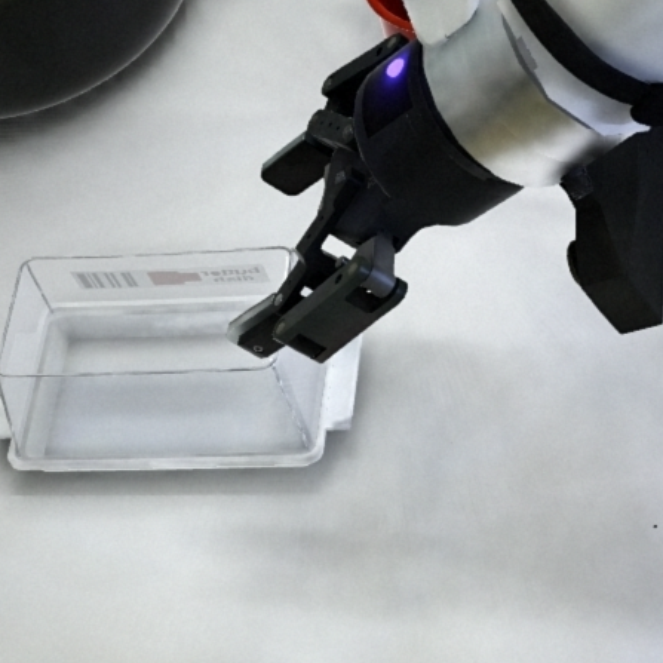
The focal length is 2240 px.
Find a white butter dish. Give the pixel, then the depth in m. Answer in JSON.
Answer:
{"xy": [338, 414], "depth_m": 1.072}

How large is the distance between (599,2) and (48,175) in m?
0.49

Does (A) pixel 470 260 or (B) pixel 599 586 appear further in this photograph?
(A) pixel 470 260

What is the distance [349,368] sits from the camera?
108.7 cm

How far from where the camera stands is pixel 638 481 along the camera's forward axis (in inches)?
41.05

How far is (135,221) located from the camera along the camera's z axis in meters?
1.20

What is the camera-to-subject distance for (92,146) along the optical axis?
4.060 feet

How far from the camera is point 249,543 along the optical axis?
1.06 meters

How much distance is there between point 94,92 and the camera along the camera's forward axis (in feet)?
4.14

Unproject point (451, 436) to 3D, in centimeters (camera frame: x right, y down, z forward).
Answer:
(5.8, 5.1, 107.7)

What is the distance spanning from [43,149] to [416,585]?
363mm

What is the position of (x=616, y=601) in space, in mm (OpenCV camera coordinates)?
(128, 122, 1007)

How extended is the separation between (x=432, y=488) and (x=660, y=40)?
1.054ft

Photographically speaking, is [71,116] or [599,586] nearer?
[599,586]

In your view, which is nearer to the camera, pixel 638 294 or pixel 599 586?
pixel 638 294

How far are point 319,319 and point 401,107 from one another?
0.10m

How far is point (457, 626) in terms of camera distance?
1.01 meters

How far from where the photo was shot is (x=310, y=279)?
37.40 inches
